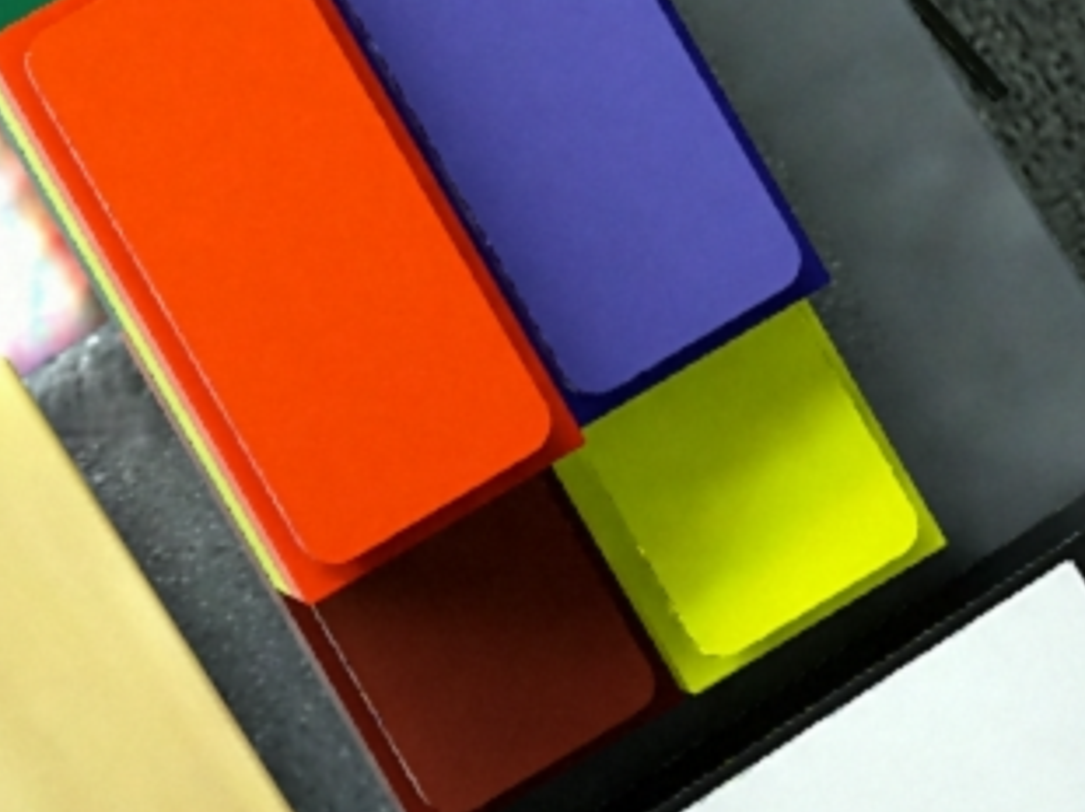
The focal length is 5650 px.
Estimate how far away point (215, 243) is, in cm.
162.3
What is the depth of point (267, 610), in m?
1.832
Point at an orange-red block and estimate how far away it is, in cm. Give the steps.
Pixel: (330, 400)
Endpoints: (137, 329), (426, 162)
Apparent size = sqrt((426 - 137)**2 + (329 - 162)**2) = 334 px
Physical size ~ 9.7 cm
Distance from the camera = focal length * physical size / apparent size = 5650 * 9.7 / 334 = 164.1 cm
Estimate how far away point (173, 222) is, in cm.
162.2
